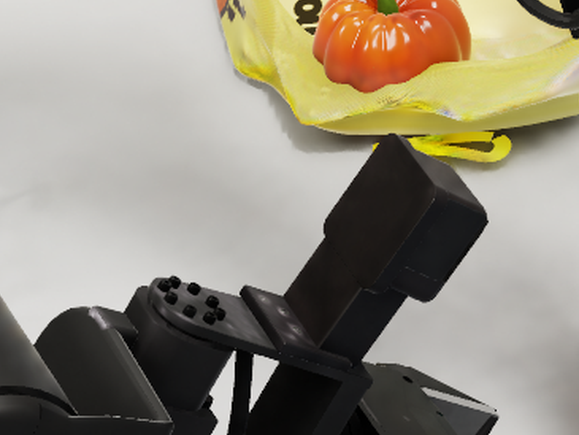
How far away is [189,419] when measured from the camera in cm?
141.7

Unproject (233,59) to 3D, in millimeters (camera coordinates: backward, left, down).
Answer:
(-2210, 31, -88)

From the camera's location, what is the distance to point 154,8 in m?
2.273

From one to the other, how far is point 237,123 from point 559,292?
0.241 meters

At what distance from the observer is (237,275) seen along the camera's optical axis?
205.9 cm

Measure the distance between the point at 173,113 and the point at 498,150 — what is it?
188 mm

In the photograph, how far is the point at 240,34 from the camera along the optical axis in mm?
2212

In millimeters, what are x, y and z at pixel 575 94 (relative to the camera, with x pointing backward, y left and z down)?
(-2130, -153, -66)

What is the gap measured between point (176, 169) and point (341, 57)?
108 mm

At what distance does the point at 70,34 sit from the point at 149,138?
0.395 ft

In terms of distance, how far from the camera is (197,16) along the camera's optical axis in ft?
7.423

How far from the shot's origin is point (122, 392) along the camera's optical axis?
1.378 metres

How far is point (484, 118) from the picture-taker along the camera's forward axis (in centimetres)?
213.0

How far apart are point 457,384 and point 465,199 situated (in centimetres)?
55.5

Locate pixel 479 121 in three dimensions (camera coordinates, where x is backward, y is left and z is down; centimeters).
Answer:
(-213.1, -10.2, -5.2)

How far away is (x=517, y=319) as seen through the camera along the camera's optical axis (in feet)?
6.588

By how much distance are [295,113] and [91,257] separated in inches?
5.63

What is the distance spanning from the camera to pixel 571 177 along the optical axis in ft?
6.904
